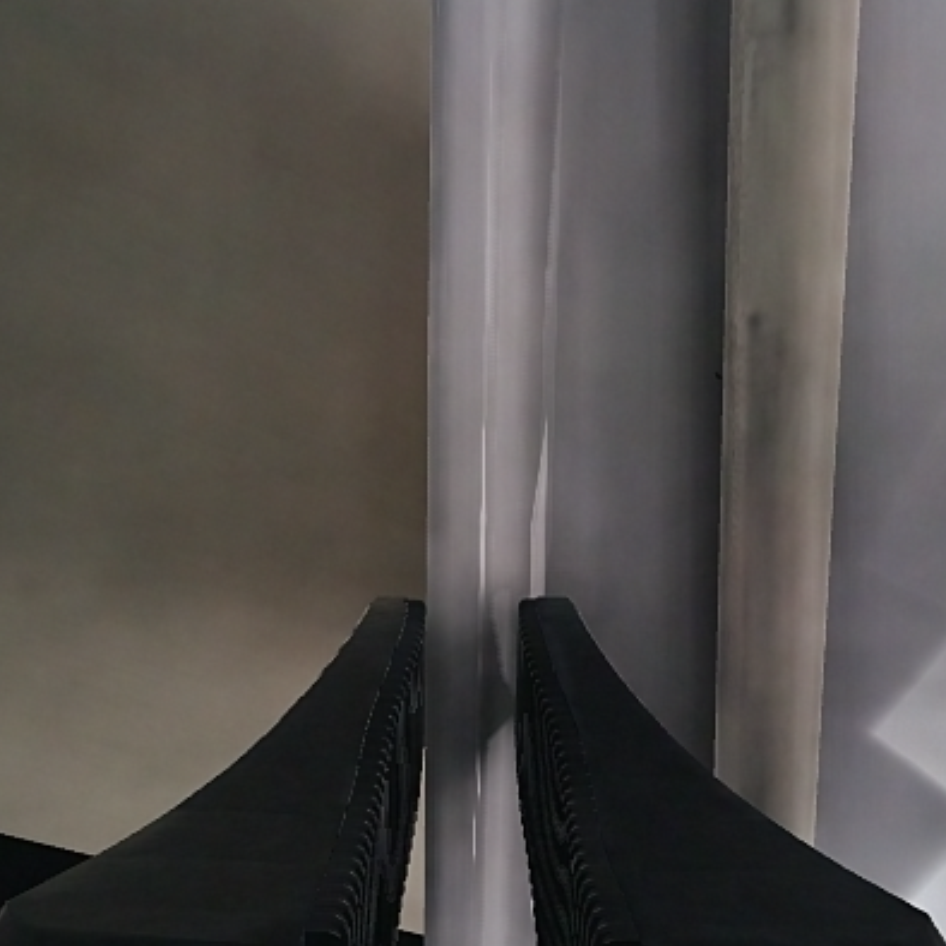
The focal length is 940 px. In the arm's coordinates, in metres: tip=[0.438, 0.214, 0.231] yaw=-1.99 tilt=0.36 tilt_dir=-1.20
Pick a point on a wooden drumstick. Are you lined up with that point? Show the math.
Wooden drumstick: pixel (786, 282)
Going straight down, the gripper lands at: (344, 483)
Offset right in the picture ≈ 0.036 m
Offset up in the picture ≈ 0.050 m
Picture right, in the arm's axes = (cos(yaw), sin(yaw)) = (cos(-1.99), sin(-1.99)) = (-0.407, -0.913)
Picture up, in the arm's axes = (-sin(yaw), cos(yaw)) = (0.913, -0.407)
Move = offset right × picture right + offset up × picture up = 0.036 × (-0.407, -0.913) + 0.050 × (0.913, -0.407) = (0.031, -0.053) m
Target = tip + move = (0.438, 0.214) + (0.031, -0.053) = (0.469, 0.161) m
Length of the move = √(0.031² + (-0.053)²) = 0.061 m
Lined up (within 0.02 m)? 0.061 ≥ 0.02, so no
